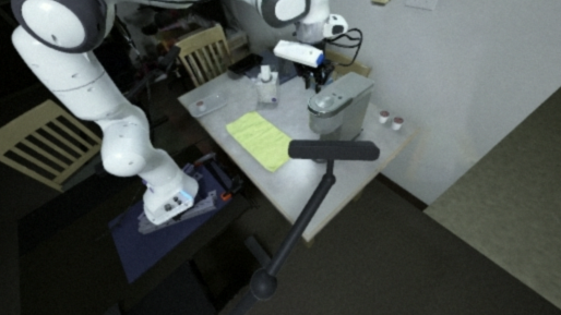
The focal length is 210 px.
Q: What's the distance from my viewpoint to the yellow cloth at column 259, row 141?
Options: 23cm | 11cm | 104cm | 49cm
A: 104cm
Q: What's the distance from my viewpoint to the wooden chair at column 205, row 38?
Options: 74cm | 165cm | 247cm | 110cm
A: 165cm
Q: What's the distance from my viewpoint to the gray coffee maker at column 331, row 109?
Options: 33cm | 15cm | 7cm | 69cm
A: 69cm
Q: What's the distance from my viewpoint to pixel column 231, row 8?
Options: 347cm | 185cm
A: 185cm
Q: What's the distance from my viewpoint to the clear plastic tray at column 215, row 100?
Options: 129cm | 68cm | 36cm | 245cm
A: 129cm
Q: What's the distance from my viewpoint to the black tray at column 255, row 59?
Options: 252cm | 150cm
A: 150cm
Q: Checking: how far is the tissue box at column 272, row 95 from my camera right now?
Options: 117cm | 255cm
A: 117cm
